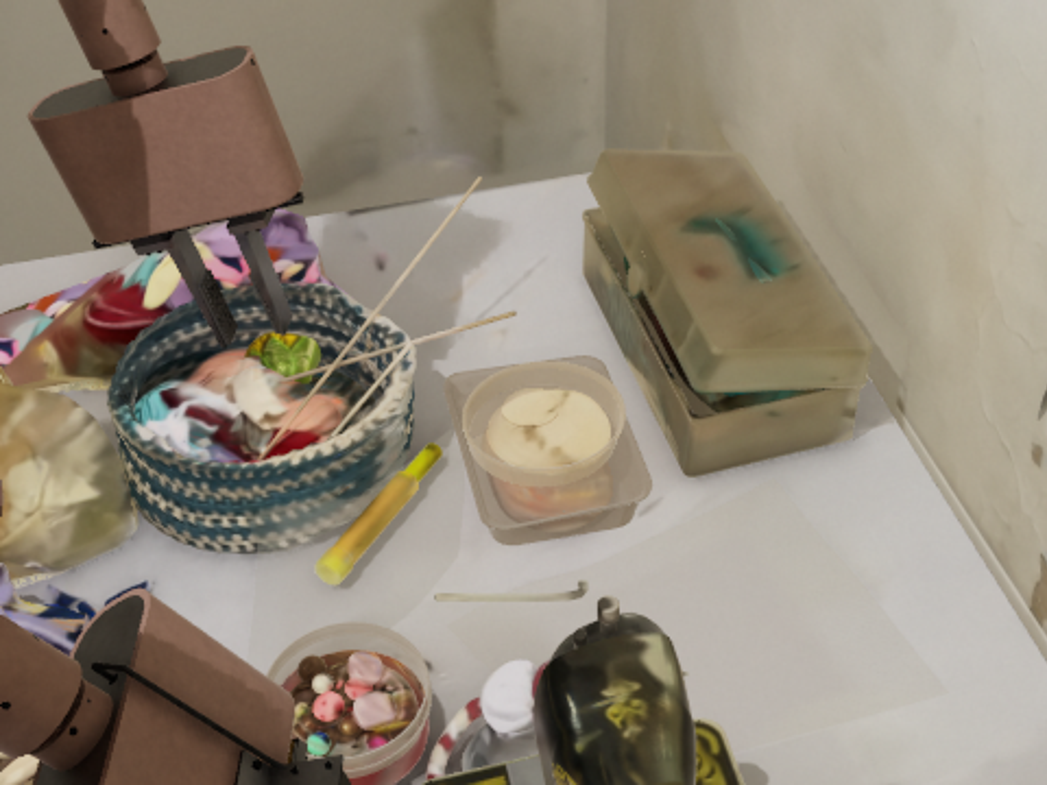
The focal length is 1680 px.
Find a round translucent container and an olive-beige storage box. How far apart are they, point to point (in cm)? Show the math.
Round translucent container: at (528, 437), depth ≈ 121.7 cm
Olive-beige storage box: at (664, 275), depth ≈ 124.6 cm
Gap across the image ≈ 15.4 cm
Depth gap = 124.6 − 121.7 = 2.9 cm
Total distance = √(gap across the image² + depth gap²) = √(15.4² + 2.9²) = 15.7 cm
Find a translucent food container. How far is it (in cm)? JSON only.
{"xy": [561, 511], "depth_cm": 117.3}
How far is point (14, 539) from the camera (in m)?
1.120
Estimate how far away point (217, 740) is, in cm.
75.3
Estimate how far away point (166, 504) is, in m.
1.162
